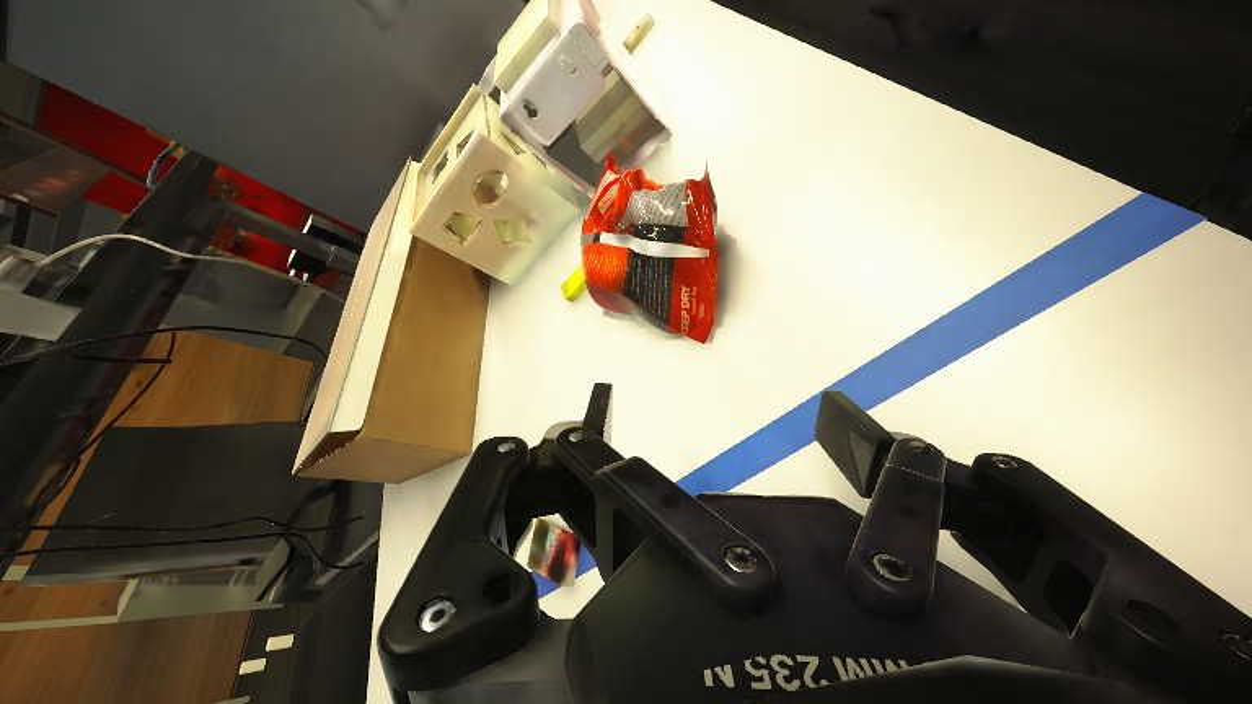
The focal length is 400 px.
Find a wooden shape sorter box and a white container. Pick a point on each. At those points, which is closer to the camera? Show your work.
Wooden shape sorter box: pixel (538, 193), depth ≈ 45.8 cm
White container: pixel (571, 88), depth ≈ 36.2 cm
Depths: 36.2 < 45.8
Answer: white container
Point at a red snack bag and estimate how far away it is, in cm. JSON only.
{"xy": [625, 233], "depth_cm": 30.5}
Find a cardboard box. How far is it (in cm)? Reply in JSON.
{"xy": [388, 357], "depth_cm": 43.7}
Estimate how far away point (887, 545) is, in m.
0.072
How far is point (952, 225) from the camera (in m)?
0.223
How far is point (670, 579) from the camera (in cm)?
7.2
